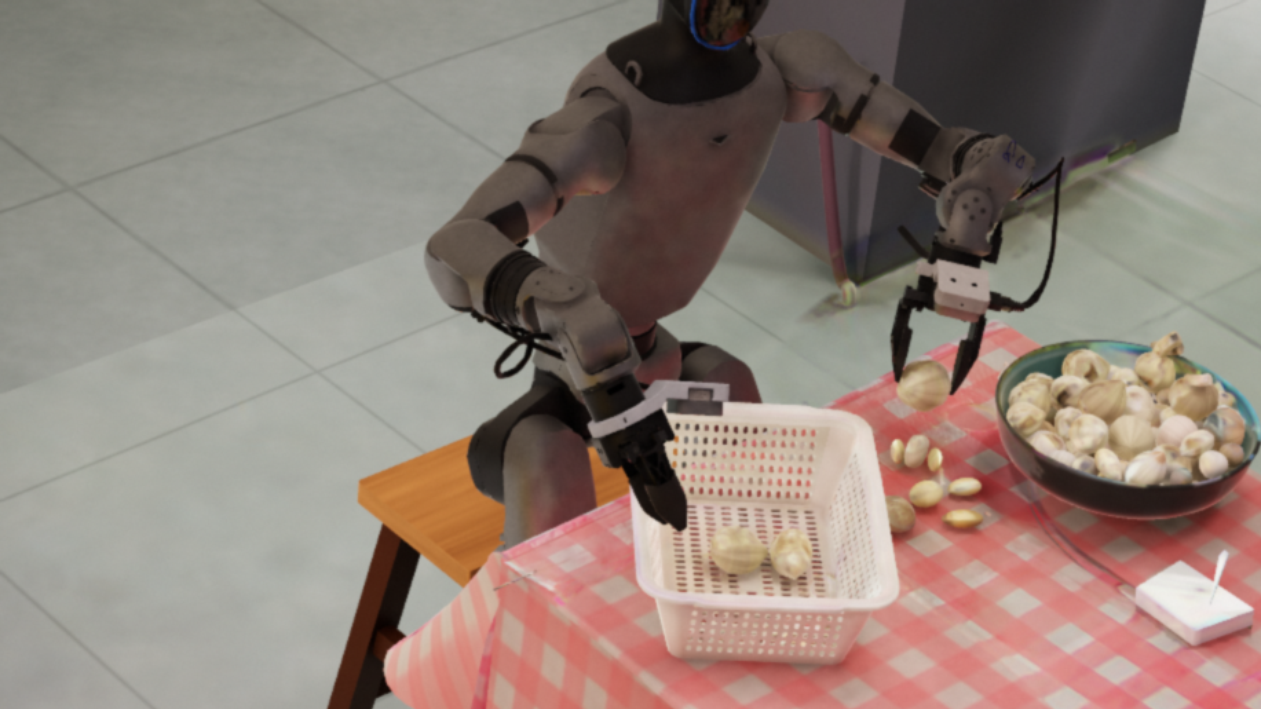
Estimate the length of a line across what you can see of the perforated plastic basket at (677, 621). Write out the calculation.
True size ≈ 23.4 cm
Edge pixels: (633, 533), (890, 533)
Size in the image = 890 - 633 = 257 px
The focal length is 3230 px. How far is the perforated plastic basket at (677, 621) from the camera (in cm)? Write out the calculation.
Depth = focal length · true size / size in the image = 3230 · 23.4 / 257 = 294.1 cm
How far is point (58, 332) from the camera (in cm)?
453.0
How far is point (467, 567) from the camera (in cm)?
346.4
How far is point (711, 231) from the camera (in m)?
3.17
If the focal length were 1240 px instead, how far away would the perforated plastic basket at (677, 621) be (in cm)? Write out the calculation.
Depth = focal length · true size / size in the image = 1240 · 23.4 / 257 = 112.9 cm
